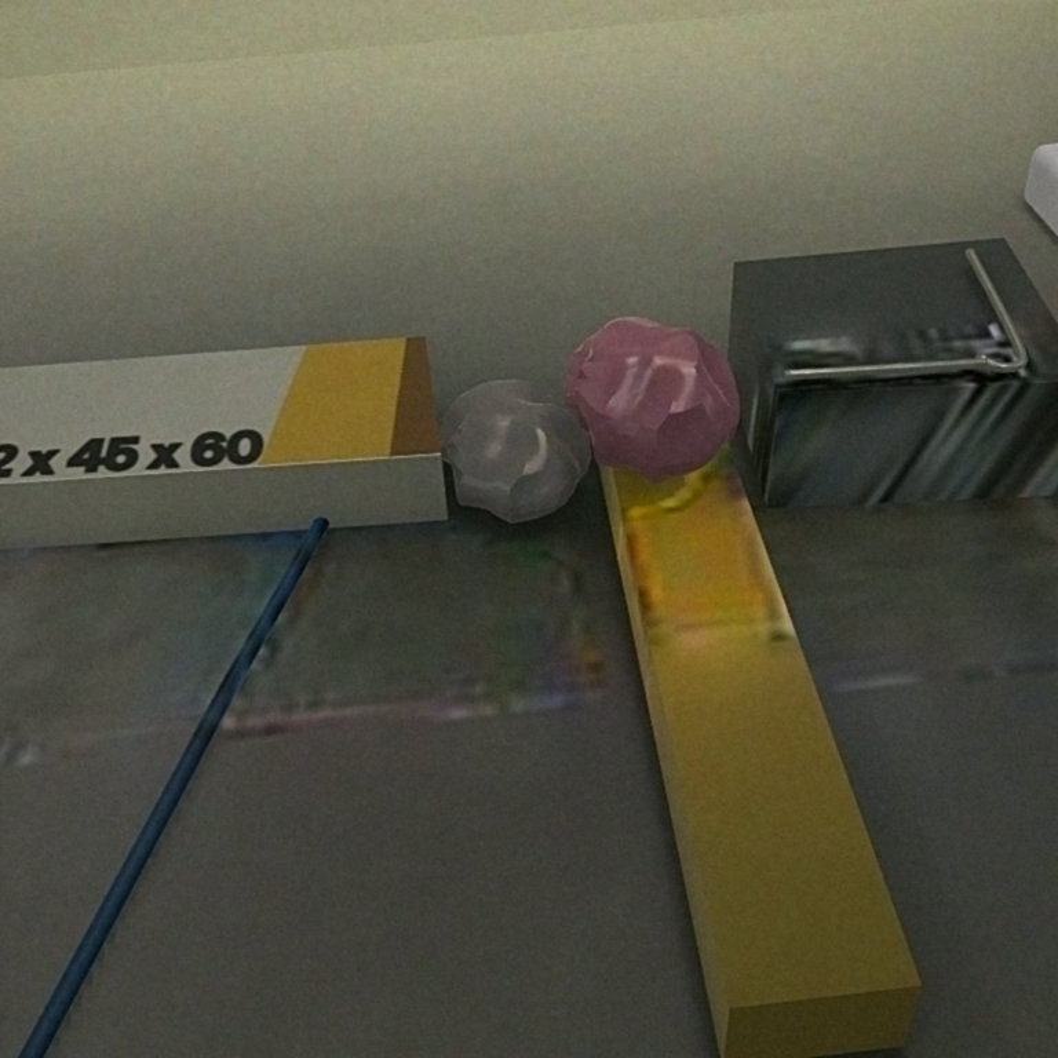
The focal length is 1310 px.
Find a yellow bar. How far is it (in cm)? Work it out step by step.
Pixel: (792, 805)
Edges: (662, 773), (833, 738)
Size in pixels = √((833 − 662)² + (773 − 738)²) = 175 px
Physical size ≈ 4.9 cm
Depth = focal length × physical size ÷ size in pixels = 1310 × 4.9 ÷ 175 = 36.7 cm
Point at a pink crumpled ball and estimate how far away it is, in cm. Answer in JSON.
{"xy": [626, 367], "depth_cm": 42.7}
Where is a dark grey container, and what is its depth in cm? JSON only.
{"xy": [825, 424], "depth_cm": 44.8}
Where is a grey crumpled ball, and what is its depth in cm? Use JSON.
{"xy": [513, 470], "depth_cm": 45.6}
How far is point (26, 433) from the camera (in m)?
0.473
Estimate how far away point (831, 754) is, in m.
0.351
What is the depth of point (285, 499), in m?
0.464
